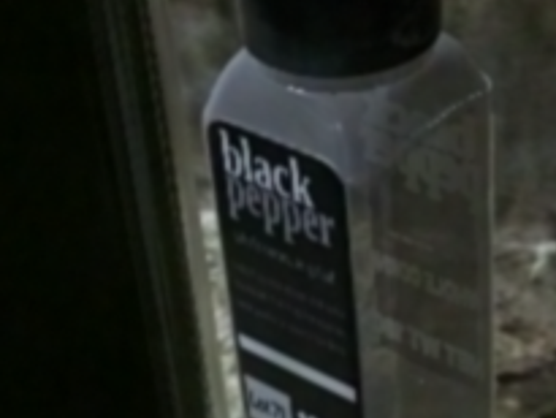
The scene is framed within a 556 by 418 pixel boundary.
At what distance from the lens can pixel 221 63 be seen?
47.7 cm

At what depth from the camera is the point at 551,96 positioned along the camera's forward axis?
1.470ft

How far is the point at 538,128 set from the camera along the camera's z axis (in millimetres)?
456

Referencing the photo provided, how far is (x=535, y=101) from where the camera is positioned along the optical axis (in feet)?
1.479

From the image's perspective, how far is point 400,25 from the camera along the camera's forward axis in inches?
12.61

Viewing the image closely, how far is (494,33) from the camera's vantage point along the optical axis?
441 millimetres

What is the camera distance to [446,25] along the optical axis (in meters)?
0.445

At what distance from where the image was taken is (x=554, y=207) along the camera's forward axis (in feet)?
1.546

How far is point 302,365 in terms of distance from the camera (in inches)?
14.62
